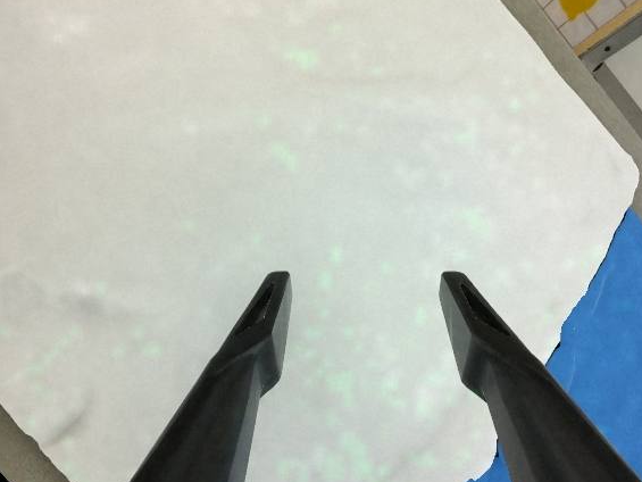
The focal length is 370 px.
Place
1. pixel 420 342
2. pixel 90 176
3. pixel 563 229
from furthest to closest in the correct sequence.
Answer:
1. pixel 563 229
2. pixel 420 342
3. pixel 90 176

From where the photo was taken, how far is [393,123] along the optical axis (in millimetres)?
217

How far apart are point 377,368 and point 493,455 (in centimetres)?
7.9

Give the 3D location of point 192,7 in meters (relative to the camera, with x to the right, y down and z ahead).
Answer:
(-0.065, -0.119, 0.189)

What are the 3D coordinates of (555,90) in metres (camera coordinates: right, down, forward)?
(0.182, -0.117, 0.284)

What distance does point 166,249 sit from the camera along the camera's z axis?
16.7 cm

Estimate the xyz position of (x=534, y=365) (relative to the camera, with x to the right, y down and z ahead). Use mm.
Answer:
(38, 22, 65)

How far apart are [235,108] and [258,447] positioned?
0.533ft

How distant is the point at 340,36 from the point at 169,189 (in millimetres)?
133

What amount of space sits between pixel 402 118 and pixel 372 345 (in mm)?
132

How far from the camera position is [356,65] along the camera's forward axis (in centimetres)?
21.7

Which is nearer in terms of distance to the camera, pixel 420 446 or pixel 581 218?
pixel 420 446

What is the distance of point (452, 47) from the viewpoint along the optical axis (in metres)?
0.247

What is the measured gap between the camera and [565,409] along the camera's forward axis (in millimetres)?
58

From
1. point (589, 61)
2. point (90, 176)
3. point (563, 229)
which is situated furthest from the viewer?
point (589, 61)

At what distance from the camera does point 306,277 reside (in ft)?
0.597

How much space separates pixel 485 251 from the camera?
21.9cm

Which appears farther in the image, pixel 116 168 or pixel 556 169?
pixel 556 169

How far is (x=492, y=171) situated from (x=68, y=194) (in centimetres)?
23.4

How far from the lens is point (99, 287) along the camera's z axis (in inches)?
6.34

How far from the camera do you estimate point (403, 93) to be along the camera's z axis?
0.726 feet

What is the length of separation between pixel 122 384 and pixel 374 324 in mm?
119

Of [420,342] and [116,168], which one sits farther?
[420,342]
